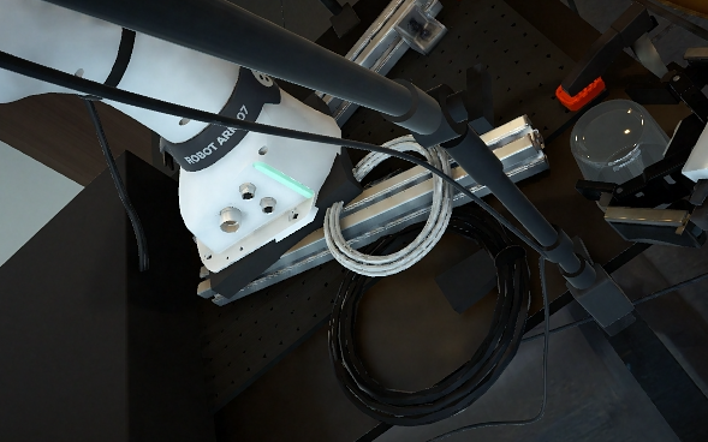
Question: I want to know how far the grey cable coil near <445, 209> is from the camera. (in centimeters)
Answer: About 59.3 cm from the camera.

Question: Quick one: the spot at <485, 101> or the spot at <322, 102>, which is farther out from the camera?
Answer: I'd go with the spot at <322, 102>.

Question: distance camera the spot at <242, 28>
(in centimeters)
Answer: Its depth is about 16.8 cm.

Question: Measure the spot at <107, 25> to the grey cable coil near <445, 209>, straight line. (in centimeters)
Answer: approx 32.6 cm

Question: Depth reading at the spot at <672, 1>? (in centimeters)
Answer: Around 74.9 cm.

Question: What's the depth to the spot at <161, 418>? (in centimeters)
Answer: Roughly 66.7 cm.

Question: The spot at <107, 25> is how far from the camera? (in centimeters)
Answer: About 51.6 cm from the camera.

Question: Roughly how far is the spot at <322, 102> from the spot at <161, 418> in the actual scene? (in centimeters)
Answer: They're about 39.9 cm apart.

